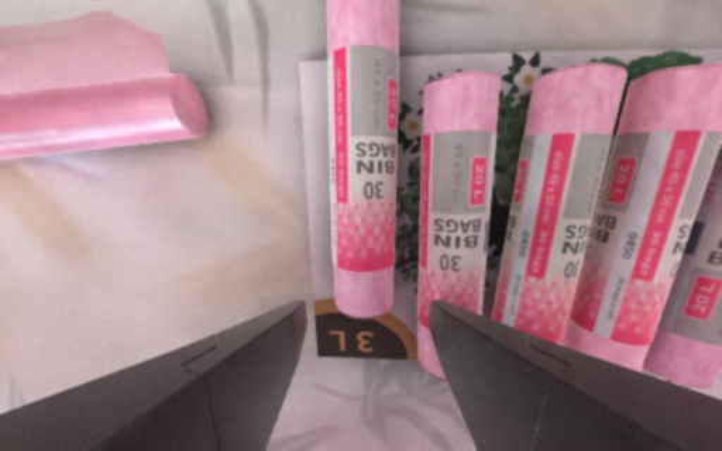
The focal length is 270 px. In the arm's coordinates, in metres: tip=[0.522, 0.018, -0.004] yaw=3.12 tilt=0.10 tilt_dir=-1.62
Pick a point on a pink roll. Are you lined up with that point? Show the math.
Pink roll: at (587, 97)
Where the gripper would land: (367, 294)
Gap right in the image ≈ 0.071 m
Gap up in the image ≈ 0.072 m
Image right, in the arm's axes = (cos(yaw), sin(yaw)) = (cos(3.12), sin(3.12)) = (-1.000, 0.022)
Image up, in the arm's axes = (-sin(yaw), cos(yaw)) = (-0.022, -1.000)
Move = gap right × image right + gap up × image up = 0.071 × (-1.000, 0.022) + 0.072 × (-0.022, -1.000) = (-0.073, -0.070) m
New position = tip + move = (0.522, 0.018) + (-0.073, -0.070) = (0.449, -0.052) m
Length of the move = √((-0.073)² + (-0.070)²) = 0.101 m
Lined up (within 0.02 m)? 0.101 ≥ 0.02, so no
